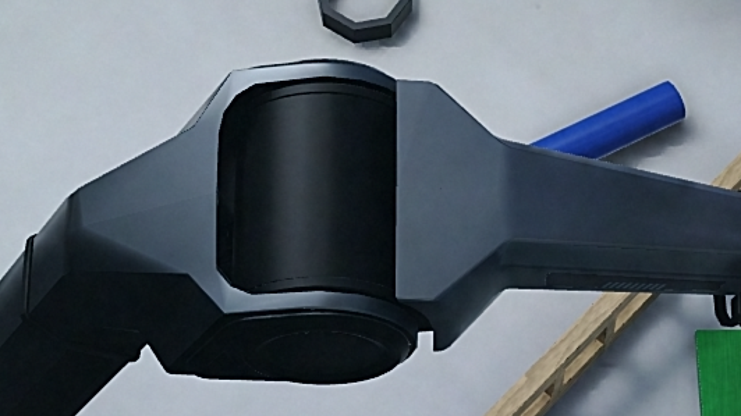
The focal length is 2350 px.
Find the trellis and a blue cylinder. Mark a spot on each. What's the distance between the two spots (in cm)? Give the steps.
Trellis: pixel (630, 305), depth: about 117.9 cm
Blue cylinder: pixel (594, 137), depth: about 121.3 cm
Gap across the image: about 8.7 cm
Depth gap = 121.3 - 117.9 = 3.4 cm
Distance = sqrt(gap across the image^2 + depth gap^2) = sqrt(8.7^2 + 3.4^2) = 9.3 cm
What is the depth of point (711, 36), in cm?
126.7
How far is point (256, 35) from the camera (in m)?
1.265
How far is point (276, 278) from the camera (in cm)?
74.9
